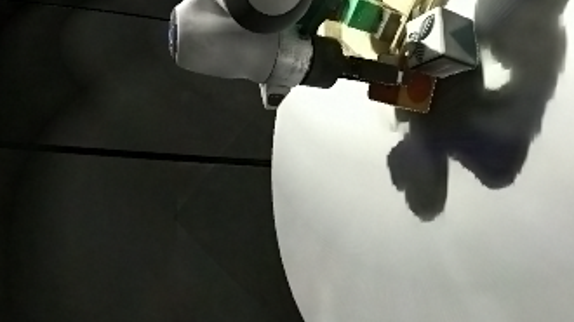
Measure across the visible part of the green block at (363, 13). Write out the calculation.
Actual size ≈ 6.5 cm
Opposite edges: (344, 7), (379, 19)
Size in the image = √((379 - 344)² + (19 - 7)²) = 37 px
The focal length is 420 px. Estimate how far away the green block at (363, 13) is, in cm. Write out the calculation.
Distance = focal length × actual size / size in the image = 420 × 6.5 / 37 = 73.8 cm
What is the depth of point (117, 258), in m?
1.01
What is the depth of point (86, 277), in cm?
91.1
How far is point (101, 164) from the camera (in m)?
1.25
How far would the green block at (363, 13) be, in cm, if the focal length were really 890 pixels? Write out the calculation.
Distance = focal length × actual size / size in the image = 890 × 6.5 / 37 = 156.4 cm
